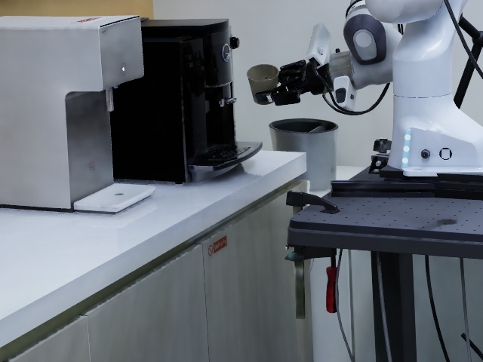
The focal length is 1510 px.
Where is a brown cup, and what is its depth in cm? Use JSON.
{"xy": [256, 87], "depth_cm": 329.1}
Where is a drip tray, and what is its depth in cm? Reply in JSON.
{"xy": [126, 205], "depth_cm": 310.7}
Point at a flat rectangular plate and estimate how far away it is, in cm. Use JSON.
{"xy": [119, 192], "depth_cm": 317.8}
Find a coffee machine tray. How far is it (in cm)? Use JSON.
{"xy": [209, 165], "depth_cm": 329.9}
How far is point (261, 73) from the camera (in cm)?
333.9
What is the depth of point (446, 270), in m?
3.541
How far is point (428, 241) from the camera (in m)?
2.561
